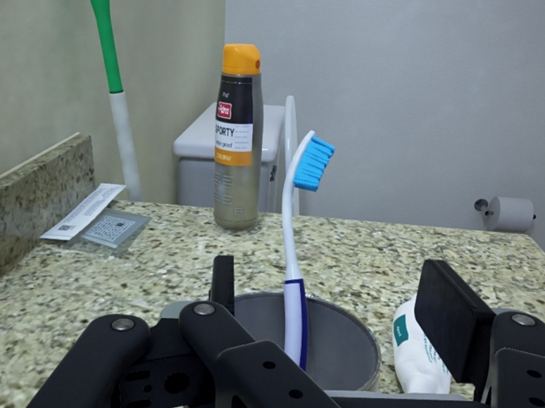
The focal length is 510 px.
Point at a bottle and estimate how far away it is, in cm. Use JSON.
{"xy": [240, 106], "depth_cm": 51.7}
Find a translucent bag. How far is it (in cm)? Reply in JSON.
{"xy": [111, 226], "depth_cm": 56.4}
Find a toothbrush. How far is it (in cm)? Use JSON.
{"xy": [306, 169], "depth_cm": 24.7}
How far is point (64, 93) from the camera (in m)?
0.594
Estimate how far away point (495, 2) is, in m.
1.467
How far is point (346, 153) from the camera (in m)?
1.727
